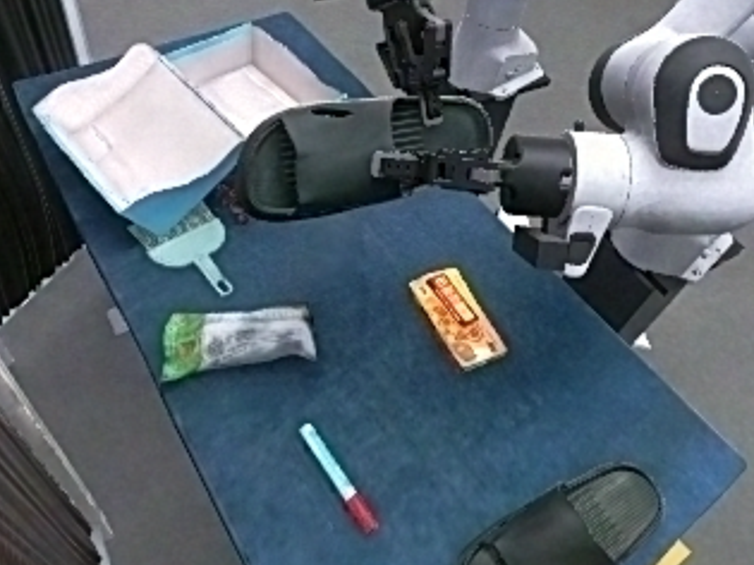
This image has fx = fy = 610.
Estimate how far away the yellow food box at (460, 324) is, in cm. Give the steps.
Real span: about 15.6 cm
Opposite edges: (429, 273), (484, 363)
Apparent span = sqrt((484 - 429)^2 + (363 - 273)^2) = 105 px
Distance = focal length * real span / apparent span = 610 * 15.6 / 105 = 90.6 cm
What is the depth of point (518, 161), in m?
0.54
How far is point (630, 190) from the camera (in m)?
0.52
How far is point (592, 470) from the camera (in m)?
0.75
